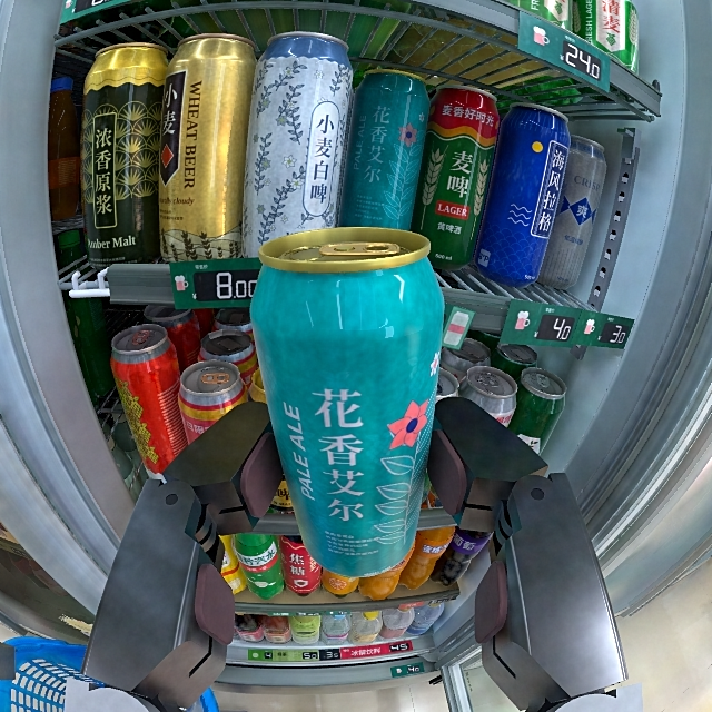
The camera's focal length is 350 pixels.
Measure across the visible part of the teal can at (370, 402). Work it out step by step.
Actual span ≈ 5.7 cm
Opposite edges: (267, 402), (434, 402)
Span in pixels = 434 - 267 = 167 px
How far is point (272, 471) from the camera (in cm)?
14.0
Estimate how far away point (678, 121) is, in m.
0.17
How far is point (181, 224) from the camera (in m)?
0.20
